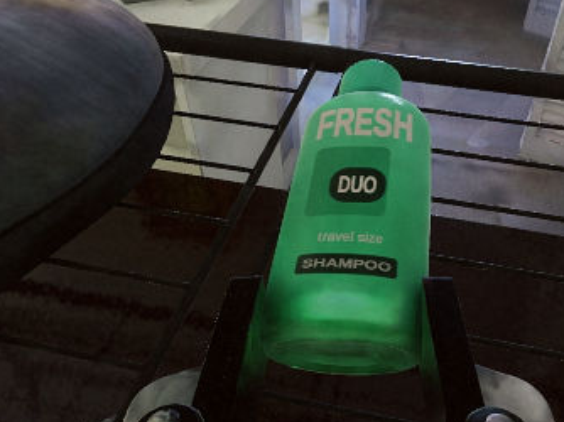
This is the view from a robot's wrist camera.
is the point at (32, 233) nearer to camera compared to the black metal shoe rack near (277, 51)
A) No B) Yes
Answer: B
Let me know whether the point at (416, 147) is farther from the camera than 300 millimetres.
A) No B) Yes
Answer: A
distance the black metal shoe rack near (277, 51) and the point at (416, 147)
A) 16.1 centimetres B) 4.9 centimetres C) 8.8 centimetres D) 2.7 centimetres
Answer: A
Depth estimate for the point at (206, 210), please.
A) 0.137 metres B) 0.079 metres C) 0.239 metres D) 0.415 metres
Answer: D
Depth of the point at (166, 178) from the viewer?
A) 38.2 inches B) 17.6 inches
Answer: B
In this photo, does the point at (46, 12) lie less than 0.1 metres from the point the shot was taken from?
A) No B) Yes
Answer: A
